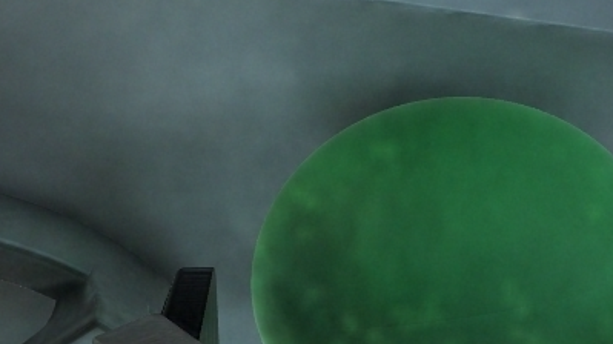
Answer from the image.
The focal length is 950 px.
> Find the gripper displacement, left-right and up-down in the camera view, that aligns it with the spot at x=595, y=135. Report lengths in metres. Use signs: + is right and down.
+0.028, -0.022
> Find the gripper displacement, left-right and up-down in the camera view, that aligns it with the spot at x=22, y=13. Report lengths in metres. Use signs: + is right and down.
-0.078, -0.048
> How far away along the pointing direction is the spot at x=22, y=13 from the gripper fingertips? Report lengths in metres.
0.008
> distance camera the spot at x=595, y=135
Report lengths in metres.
0.186
